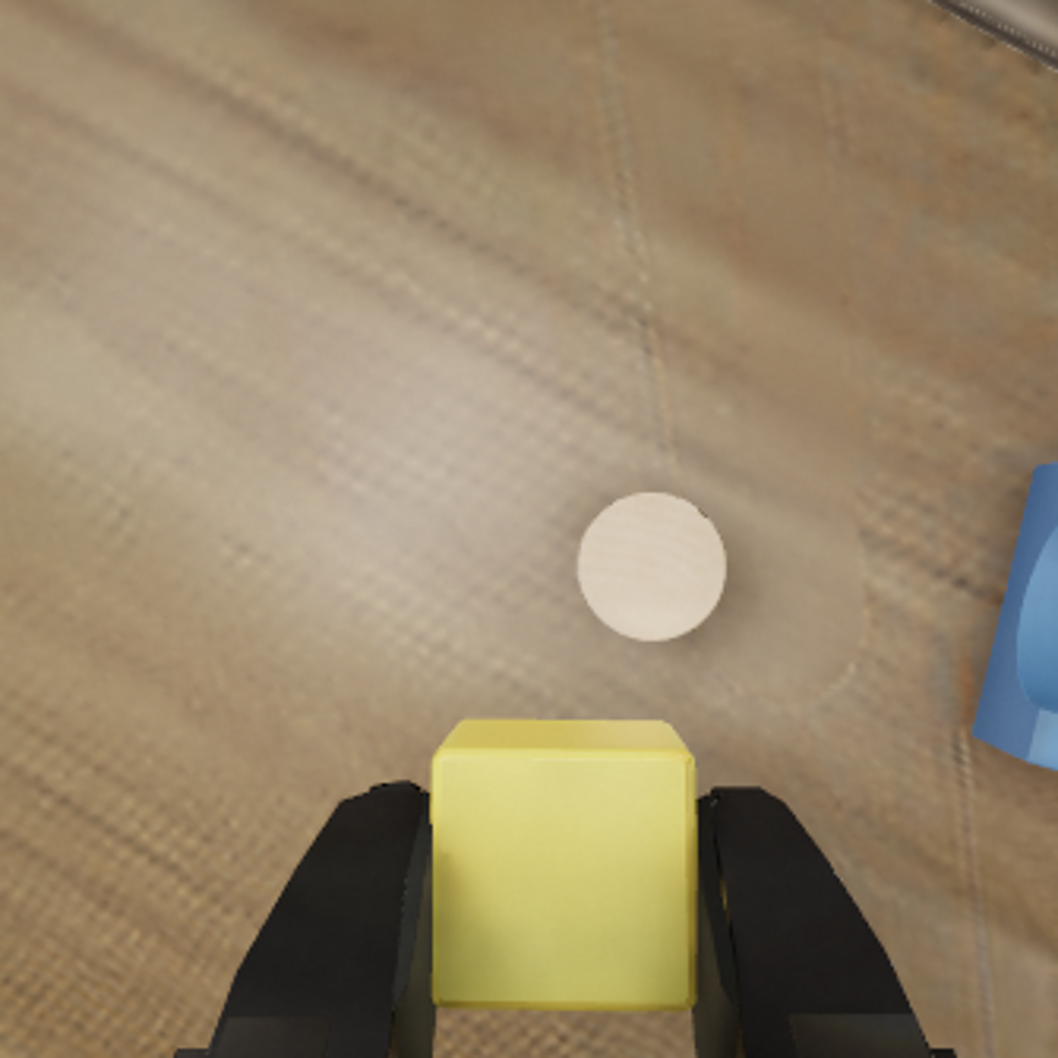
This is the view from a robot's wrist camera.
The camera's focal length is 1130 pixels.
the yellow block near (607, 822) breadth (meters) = 0.030
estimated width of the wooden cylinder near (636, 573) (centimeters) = 2.8
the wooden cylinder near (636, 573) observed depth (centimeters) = 21.6
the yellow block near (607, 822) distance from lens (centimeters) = 12.8
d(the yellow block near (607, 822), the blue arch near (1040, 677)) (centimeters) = 13.4
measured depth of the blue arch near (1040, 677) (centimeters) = 22.7
